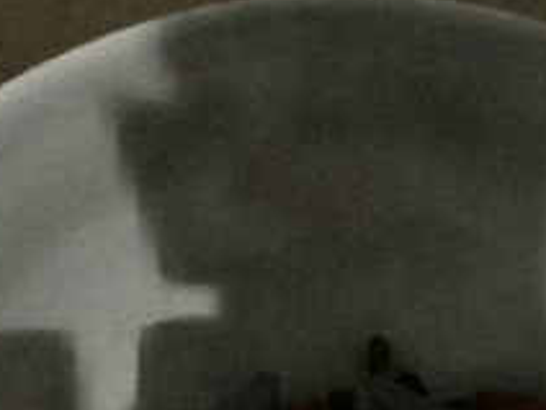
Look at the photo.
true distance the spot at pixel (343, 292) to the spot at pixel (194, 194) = 39 mm
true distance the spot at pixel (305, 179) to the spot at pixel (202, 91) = 27 mm
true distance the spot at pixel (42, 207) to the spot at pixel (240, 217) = 37 mm
